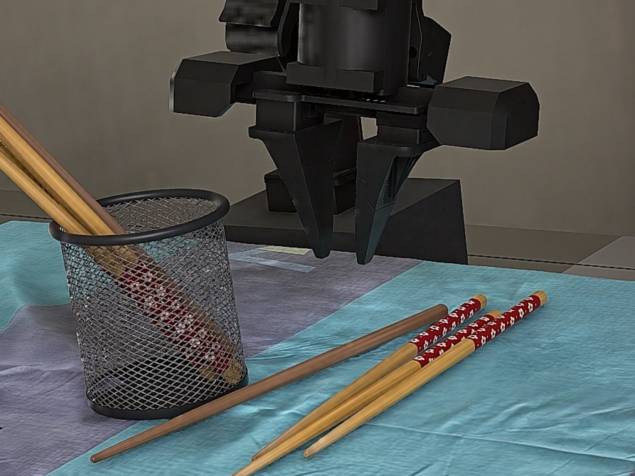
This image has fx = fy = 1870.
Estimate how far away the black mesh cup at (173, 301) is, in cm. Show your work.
Physical span ~ 8.2 cm
Edges: (73, 313), (234, 295)
Apparent span = sqrt((234 - 73)**2 + (313 - 295)**2) = 162 px
Distance = focal length * physical span / apparent span = 1870 * 8.2 / 162 = 94.7 cm
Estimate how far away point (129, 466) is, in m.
0.885
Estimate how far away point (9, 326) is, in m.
1.116
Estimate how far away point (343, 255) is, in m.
1.192
